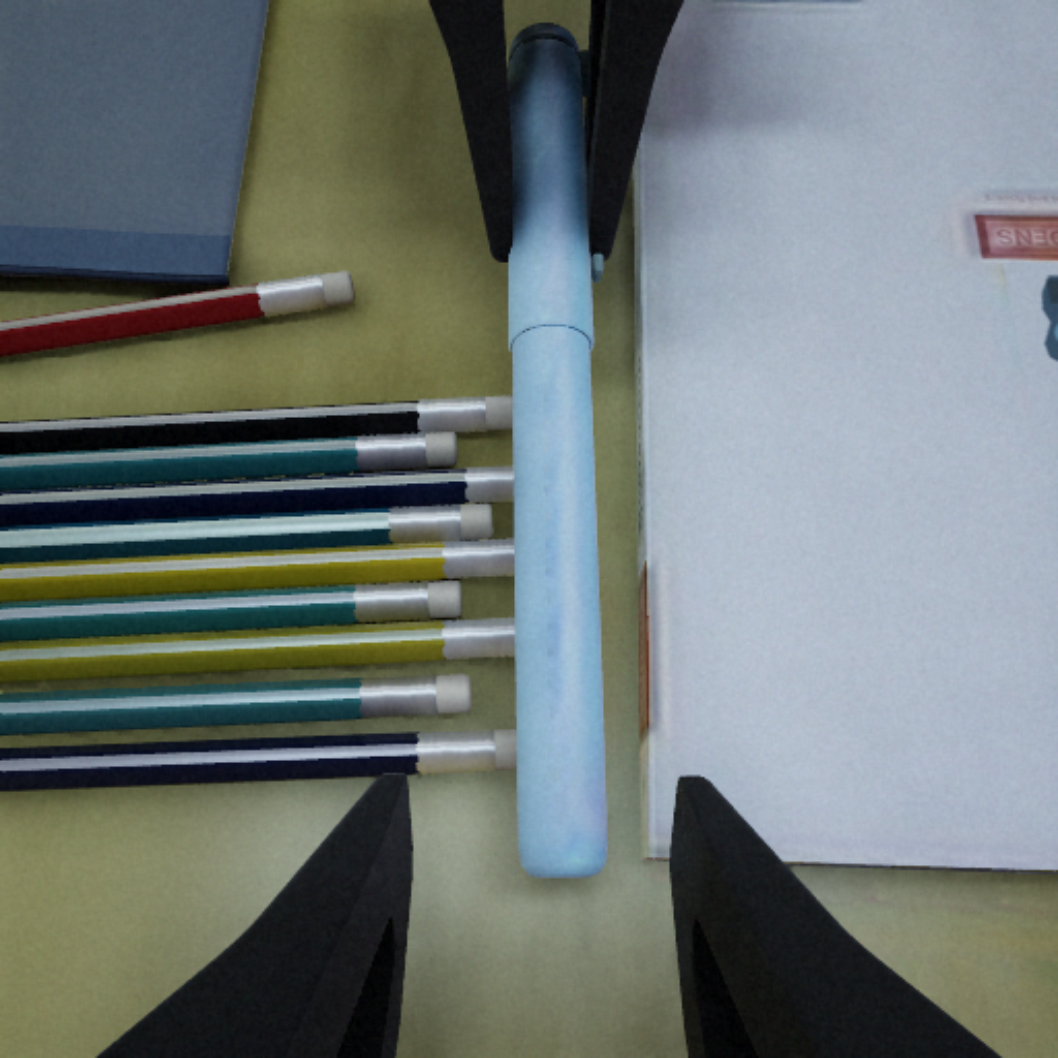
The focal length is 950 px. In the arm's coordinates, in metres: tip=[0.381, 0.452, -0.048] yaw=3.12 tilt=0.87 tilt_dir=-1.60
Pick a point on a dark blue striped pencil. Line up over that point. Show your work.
Dark blue striped pencil: pixel (73, 759)
Spot straight below the gripper: (539, 825)
Offset right in the image ≈ -0.077 m
Offset up in the image ≈ 0.013 m
Image right, in the arm's axes = (cos(yaw), sin(yaw)) = (cos(3.12), sin(3.12)) = (-1.000, 0.022)
Image up, in the arm's axes = (-sin(yaw), cos(yaw)) = (-0.022, -1.000)
Move = offset right · image right + offset up · image up = -0.077 · (-1.000, 0.022) + 0.013 · (-0.022, -1.000) = (0.077, -0.015) m
New position = tip + move = (0.381, 0.452) + (0.077, -0.015) = (0.458, 0.437) m
Distance to move = √(0.077² + (-0.015)²) = 0.078 m
Lined up before moving (within 0.02 m)? 0.078 ≥ 0.02, so no
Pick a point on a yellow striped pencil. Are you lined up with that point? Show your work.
Yellow striped pencil: pixel (406, 649)
Spot straight below the gripper: (539, 825)
Offset right in the image ≈ -0.023 m
Offset up in the image ≈ 0.033 m
Image right, in the arm's axes = (cos(yaw), sin(yaw)) = (cos(3.12), sin(3.12)) = (-1.000, 0.022)
Image up, in the arm's axes = (-sin(yaw), cos(yaw)) = (-0.022, -1.000)
Move = offset right · image right + offset up · image up = -0.023 · (-1.000, 0.022) + 0.033 · (-0.022, -1.000) = (0.022, -0.034) m
New position = tip + move = (0.381, 0.452) + (0.022, -0.034) = (0.403, 0.418) m
Distance to move = √(0.022² + (-0.034)²) = 0.040 m
Lined up (within 0.02 m)? 0.040 ≥ 0.02, so no
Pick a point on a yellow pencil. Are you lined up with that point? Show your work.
Yellow pencil: pixel (230, 565)
Spot straight below the gripper: (539, 825)
Offset right in the image ≈ -0.056 m
Offset up in the image ≈ 0.048 m
Image right, in the arm's axes = (cos(yaw), sin(yaw)) = (cos(3.12), sin(3.12)) = (-1.000, 0.022)
Image up, in the arm's axes = (-sin(yaw), cos(yaw)) = (-0.022, -1.000)
Move = offset right · image right + offset up · image up = -0.056 · (-1.000, 0.022) + 0.048 · (-0.022, -1.000) = (0.055, -0.049) m
New position = tip + move = (0.381, 0.452) + (0.055, -0.049) = (0.436, 0.403) m
Distance to move = √(0.055² + (-0.049)²) = 0.074 m
Lined up (within 0.02 m)? 0.074 ≥ 0.02, so no
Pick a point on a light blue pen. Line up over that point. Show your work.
Light blue pen: pixel (561, 538)
Spot straight below the gripper: (539, 825)
Offset right in the image ≈ 0.003 m
Offset up in the image ≈ 0.039 m
Image right, in the arm's axes = (cos(yaw), sin(yaw)) = (cos(3.12), sin(3.12)) = (-1.000, 0.022)
Image up, in the arm's axes = (-sin(yaw), cos(yaw)) = (-0.022, -1.000)
Move = offset right · image right + offset up · image up = 0.003 · (-1.000, 0.022) + 0.039 · (-0.022, -1.000) = (-0.004, -0.039) m
New position = tip + move = (0.381, 0.452) + (-0.004, -0.039) = (0.377, 0.413) m
Distance to move = √((-0.004)² + (-0.039)²) = 0.039 m
Lined up before moving (within 0.02 m)? 0.039 ≥ 0.02, so no
